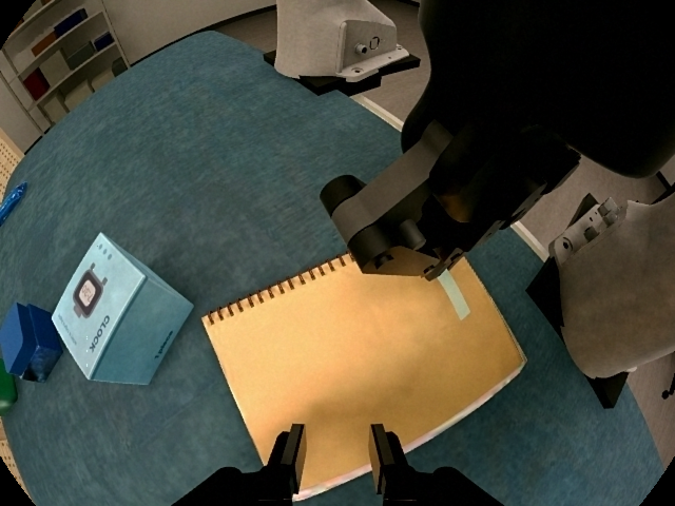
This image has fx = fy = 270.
lateral/vertical alignment correction for the blue block
Left 0.296 meters, up 0.012 meters.
Do we move right or left to line up with the pale green strip?
Right.
vertical distance from gripper axis to the pale green strip (tool frame)?
Up 0.082 meters.
Fingertips to the light blue box @ x=141, y=313: how far?
0.143 meters.
Would the tool's pointing direction hit within 0.03 meters of the point at x=306, y=478?
No.
What horizontal-and-vertical displacement aligns the gripper with the point at x=602, y=366?
Right 0.231 meters, up 0.004 meters.
how far do I still have to push forward to be even with the blue block
0.030 meters.
so is the point at x=608, y=305 left of the tool tip or what
No.
